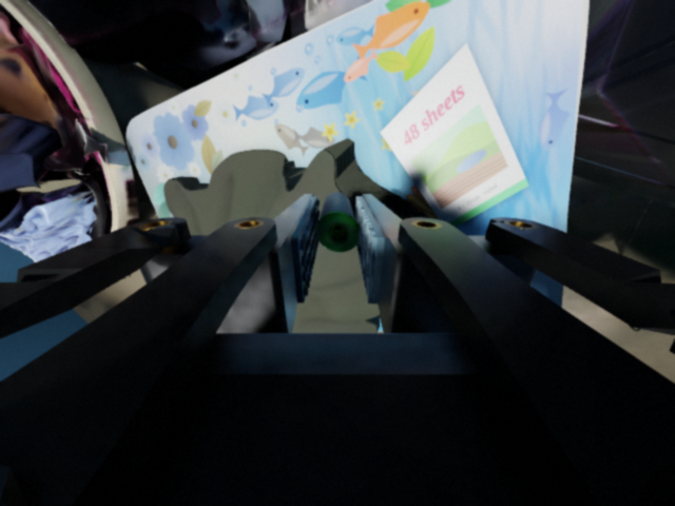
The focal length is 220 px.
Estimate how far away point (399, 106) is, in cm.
24.0
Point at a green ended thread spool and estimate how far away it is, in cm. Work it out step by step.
Pixel: (332, 219)
Edges: (318, 221), (356, 221)
Size in the image = 356 - 318 = 38 px
Real size ~ 1.7 cm
Distance = focal length * real size / size in the image = 220 * 1.7 / 38 = 9.8 cm
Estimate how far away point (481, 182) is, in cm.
23.8
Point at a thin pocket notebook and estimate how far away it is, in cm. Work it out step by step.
Pixel: (477, 174)
Edges: (423, 87), (490, 206)
Size in the image = sqrt((490 - 423)**2 + (206 - 87)**2) = 137 px
Real size ~ 14.7 cm
Distance = focal length * real size / size in the image = 220 * 14.7 / 137 = 23.6 cm
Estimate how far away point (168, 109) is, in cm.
32.2
